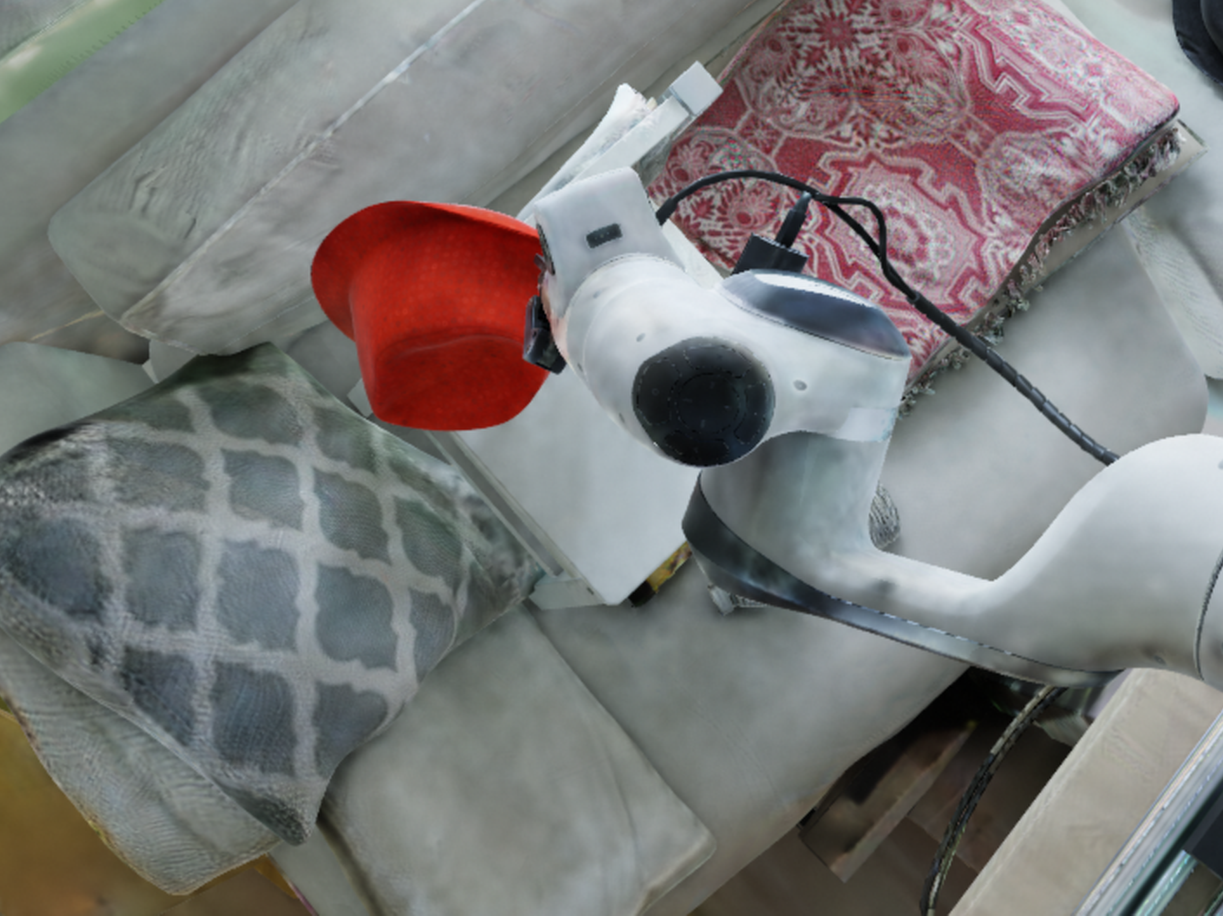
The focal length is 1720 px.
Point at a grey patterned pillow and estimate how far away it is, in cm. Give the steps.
Pixel: (304, 542)
Endpoints: (34, 752), (395, 437)
Span in pixels = sqrt((395 - 34)^2 + (752 - 437)^2) = 479 px
Physical span: about 43.3 cm
Distance = focal length * physical span / span in pixels = 1720 * 43.3 / 479 = 155.5 cm
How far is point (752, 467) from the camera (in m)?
0.935
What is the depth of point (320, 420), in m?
1.633
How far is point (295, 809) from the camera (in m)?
1.453
